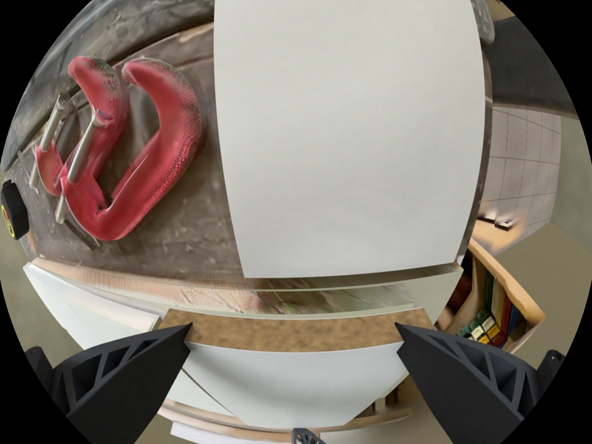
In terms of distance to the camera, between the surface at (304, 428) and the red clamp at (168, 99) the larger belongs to the surface at (304, 428).
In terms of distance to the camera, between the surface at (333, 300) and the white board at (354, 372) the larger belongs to the surface at (333, 300).
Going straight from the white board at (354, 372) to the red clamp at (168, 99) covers 14.4 centimetres.
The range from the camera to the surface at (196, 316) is 7.9 centimetres.
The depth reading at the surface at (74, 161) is 6.9 centimetres.
